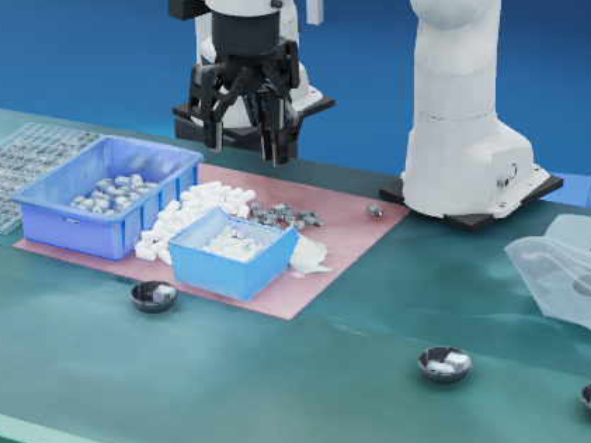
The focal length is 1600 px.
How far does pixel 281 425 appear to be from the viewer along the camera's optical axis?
1.789 metres

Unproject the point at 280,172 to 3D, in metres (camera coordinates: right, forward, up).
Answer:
(-0.023, 2.383, 0.073)

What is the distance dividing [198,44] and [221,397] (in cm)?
81.8

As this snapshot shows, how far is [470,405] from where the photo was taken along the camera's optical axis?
5.962 ft

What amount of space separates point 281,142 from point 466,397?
0.516 meters

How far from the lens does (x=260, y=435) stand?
1.773 metres

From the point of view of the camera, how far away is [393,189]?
2.290m

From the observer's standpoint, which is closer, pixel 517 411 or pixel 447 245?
pixel 517 411

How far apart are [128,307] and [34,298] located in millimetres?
127

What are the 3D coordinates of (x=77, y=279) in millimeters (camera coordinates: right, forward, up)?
(-286, 2103, -76)

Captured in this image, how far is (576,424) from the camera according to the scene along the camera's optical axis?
1.781 m

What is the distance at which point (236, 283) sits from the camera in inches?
79.66

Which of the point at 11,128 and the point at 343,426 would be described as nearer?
the point at 343,426

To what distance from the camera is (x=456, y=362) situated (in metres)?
1.853

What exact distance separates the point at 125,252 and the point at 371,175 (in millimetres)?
420

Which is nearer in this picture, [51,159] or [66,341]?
[66,341]

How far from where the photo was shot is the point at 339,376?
6.161 ft
